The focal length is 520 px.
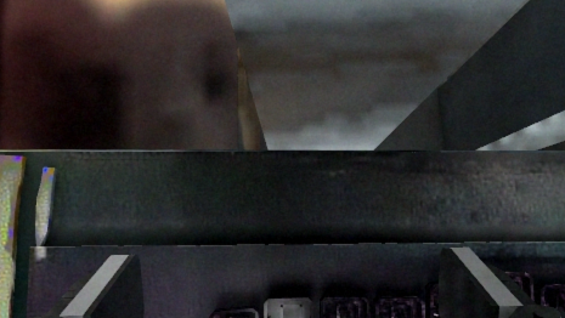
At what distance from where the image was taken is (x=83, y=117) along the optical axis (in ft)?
1.915

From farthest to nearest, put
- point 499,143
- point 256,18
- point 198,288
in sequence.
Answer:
1. point 499,143
2. point 256,18
3. point 198,288

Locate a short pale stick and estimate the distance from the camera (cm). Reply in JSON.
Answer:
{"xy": [46, 211], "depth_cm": 20.0}

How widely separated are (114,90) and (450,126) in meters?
0.599

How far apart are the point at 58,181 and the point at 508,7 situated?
0.726ft

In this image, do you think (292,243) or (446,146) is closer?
(292,243)

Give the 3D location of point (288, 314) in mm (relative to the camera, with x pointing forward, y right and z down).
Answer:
(189, 2, 57)

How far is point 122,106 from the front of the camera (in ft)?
1.918

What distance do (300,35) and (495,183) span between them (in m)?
0.121

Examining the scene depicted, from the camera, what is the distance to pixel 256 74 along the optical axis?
0.323 metres

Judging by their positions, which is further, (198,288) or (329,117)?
(329,117)

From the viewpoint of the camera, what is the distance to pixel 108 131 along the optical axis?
581 mm

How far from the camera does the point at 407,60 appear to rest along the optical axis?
323 mm

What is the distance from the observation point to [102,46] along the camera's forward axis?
1.951ft

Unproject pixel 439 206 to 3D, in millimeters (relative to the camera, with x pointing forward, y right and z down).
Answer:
(201, 61, 19)

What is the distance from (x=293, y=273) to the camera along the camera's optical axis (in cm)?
19.4

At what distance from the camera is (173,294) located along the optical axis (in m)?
0.194

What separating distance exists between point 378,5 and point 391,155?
77mm
